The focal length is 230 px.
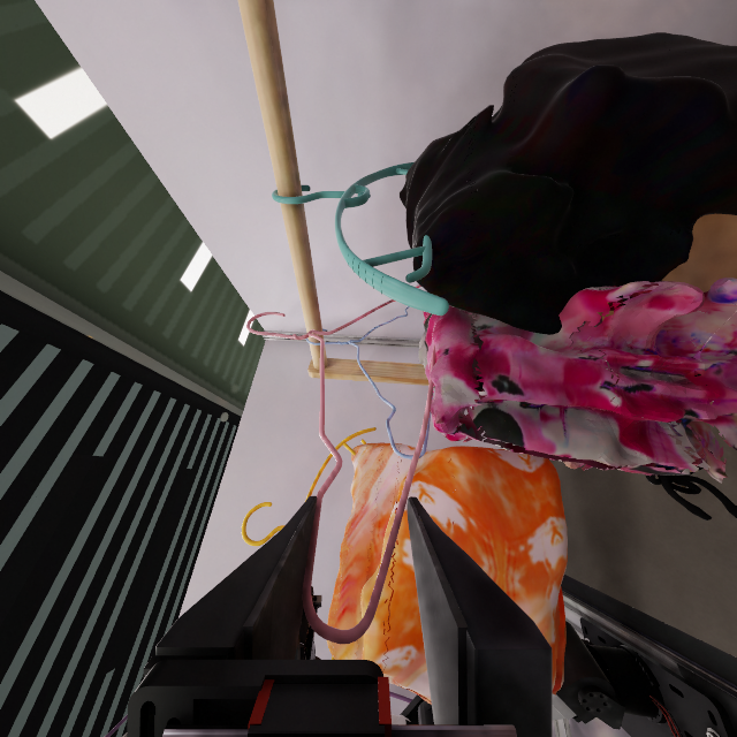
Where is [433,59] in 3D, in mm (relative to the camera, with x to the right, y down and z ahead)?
(93, -444, 328)

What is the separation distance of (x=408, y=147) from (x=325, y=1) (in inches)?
7.50

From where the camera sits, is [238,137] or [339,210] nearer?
[339,210]

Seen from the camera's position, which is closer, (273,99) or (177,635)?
(177,635)

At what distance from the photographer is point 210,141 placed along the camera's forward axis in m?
0.427

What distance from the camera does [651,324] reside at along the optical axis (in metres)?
0.185

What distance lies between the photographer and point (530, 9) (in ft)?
0.951

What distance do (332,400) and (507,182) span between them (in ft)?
2.575

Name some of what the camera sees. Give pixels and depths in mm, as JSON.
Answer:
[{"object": "pink patterned garment", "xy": [552, 390], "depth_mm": 170}, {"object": "wooden clothes rack", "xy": [258, 30], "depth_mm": 188}, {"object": "pink hanger", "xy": [328, 630], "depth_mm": 99}, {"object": "teal hanger", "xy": [373, 275], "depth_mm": 152}]

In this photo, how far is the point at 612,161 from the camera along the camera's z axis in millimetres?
179

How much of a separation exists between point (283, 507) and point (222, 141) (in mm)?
907

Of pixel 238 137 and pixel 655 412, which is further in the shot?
pixel 238 137

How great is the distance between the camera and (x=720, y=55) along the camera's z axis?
19.1cm

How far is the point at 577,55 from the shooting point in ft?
0.715

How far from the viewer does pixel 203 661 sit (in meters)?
0.059

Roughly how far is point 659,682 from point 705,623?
0.385 ft

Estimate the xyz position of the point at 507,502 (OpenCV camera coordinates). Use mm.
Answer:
(183, 177, 302)

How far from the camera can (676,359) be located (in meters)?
0.174
